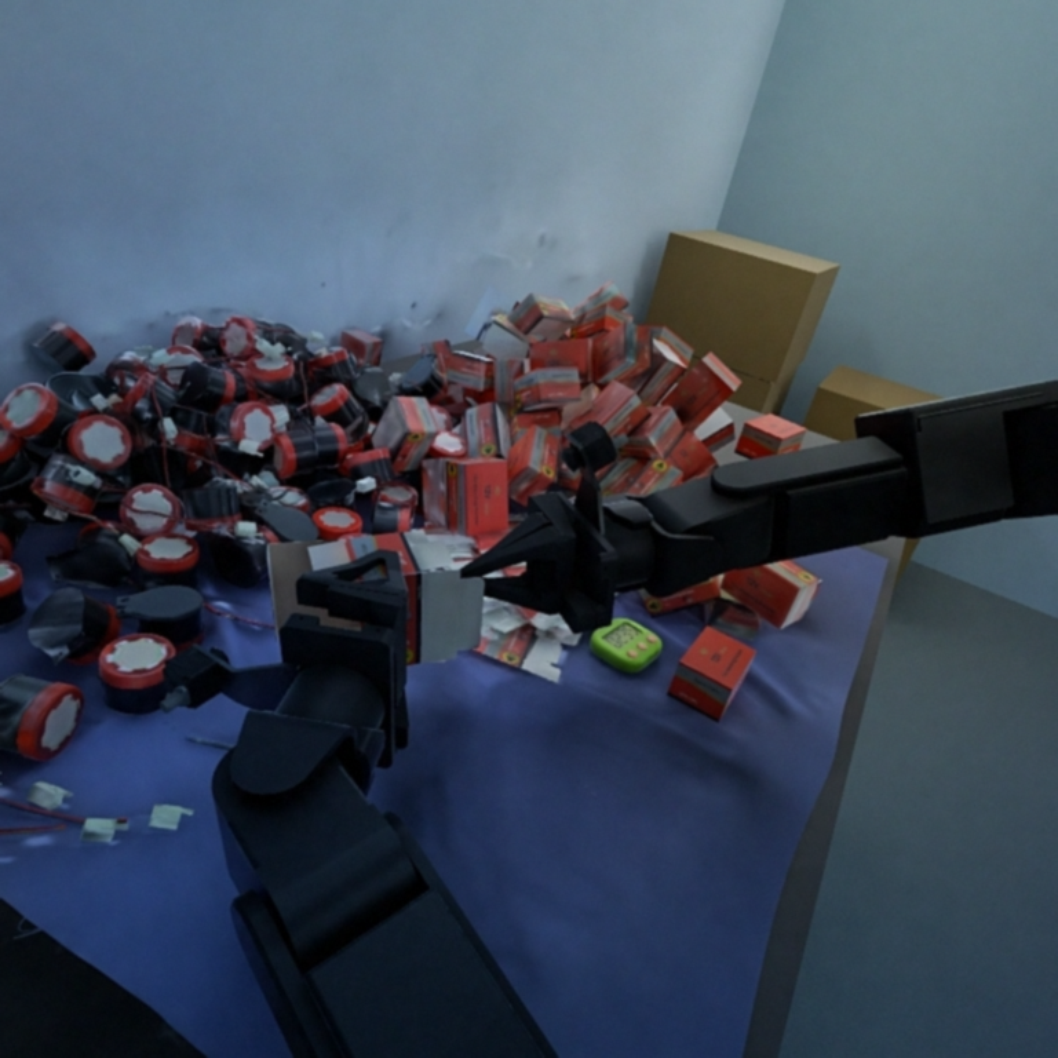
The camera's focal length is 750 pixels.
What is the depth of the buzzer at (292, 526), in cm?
72.8
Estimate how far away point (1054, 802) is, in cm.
183.8
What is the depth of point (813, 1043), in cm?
121.1
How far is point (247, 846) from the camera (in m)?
0.330
